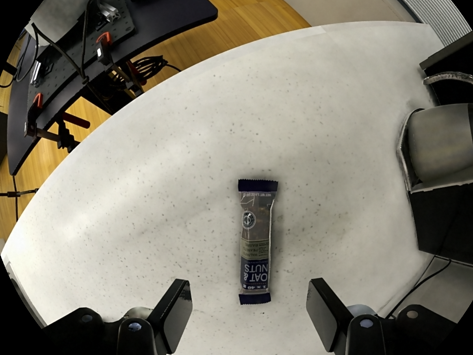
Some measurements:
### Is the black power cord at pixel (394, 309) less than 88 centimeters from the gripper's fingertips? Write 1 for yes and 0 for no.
1

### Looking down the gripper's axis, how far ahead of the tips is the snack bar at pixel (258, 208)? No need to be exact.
11 centimeters.

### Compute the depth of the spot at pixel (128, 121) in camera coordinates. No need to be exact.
20 centimeters.

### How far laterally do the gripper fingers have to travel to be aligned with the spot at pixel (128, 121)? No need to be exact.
16 centimeters left.

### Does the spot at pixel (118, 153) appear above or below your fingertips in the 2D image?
The spot at pixel (118, 153) appears above the fingertips in the 2D image.

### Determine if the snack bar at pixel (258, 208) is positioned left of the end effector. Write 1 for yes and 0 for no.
0

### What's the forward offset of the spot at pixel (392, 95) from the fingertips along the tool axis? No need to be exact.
16 centimeters.

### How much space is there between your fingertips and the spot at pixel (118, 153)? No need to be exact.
22 centimeters.

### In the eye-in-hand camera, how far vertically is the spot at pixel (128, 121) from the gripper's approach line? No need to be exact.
14 centimeters up.

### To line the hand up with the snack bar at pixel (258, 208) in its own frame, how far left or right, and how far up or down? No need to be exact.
1 centimeter right, 3 centimeters up.

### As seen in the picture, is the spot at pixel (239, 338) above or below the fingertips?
The spot at pixel (239, 338) appears below the fingertips in the picture.

